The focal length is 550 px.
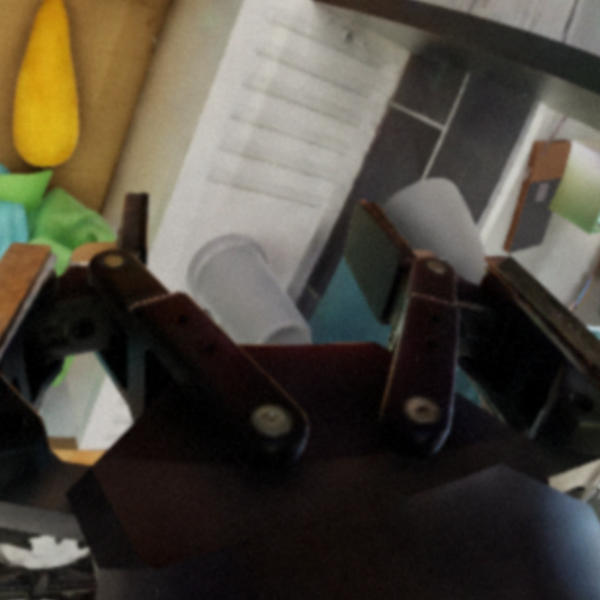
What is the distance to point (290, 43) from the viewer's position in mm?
264

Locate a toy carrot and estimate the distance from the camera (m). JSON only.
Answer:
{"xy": [45, 86], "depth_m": 0.262}

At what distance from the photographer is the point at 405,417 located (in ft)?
0.285

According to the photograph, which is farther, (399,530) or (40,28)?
(40,28)

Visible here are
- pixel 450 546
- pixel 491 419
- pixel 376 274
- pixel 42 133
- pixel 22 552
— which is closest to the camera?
pixel 450 546

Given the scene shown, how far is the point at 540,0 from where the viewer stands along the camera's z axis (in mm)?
207

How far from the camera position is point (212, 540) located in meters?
0.068

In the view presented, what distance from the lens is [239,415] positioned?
3.17 inches

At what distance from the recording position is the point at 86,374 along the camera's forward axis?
36.8 centimetres

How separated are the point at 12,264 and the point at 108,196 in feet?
0.940

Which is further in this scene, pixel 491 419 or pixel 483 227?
pixel 483 227

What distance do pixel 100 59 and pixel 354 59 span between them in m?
0.159

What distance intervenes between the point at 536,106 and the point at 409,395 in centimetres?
20.9

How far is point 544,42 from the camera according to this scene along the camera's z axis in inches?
6.52

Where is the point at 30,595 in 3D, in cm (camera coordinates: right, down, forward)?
(-21.9, 27.1, 39.5)

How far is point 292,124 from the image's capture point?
11.55 inches

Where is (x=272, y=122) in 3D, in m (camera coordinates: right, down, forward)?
(-0.013, -0.096, 0.287)

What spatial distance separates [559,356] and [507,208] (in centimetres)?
148.6
